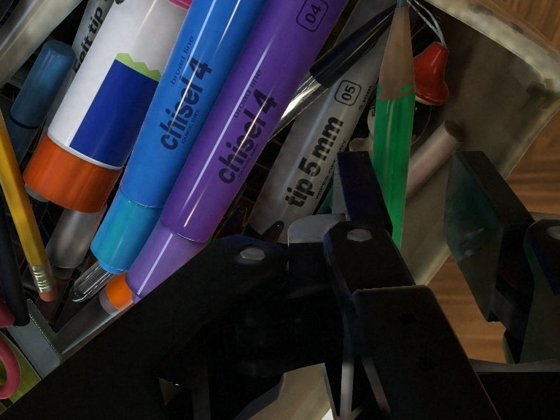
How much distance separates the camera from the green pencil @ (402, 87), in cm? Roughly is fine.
~16 cm
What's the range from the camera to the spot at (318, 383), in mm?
~222 mm
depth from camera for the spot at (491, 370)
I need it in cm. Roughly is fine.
~10 cm
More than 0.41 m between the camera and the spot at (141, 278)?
nope
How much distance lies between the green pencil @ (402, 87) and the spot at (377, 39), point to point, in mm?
~40 mm
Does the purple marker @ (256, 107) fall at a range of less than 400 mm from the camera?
yep
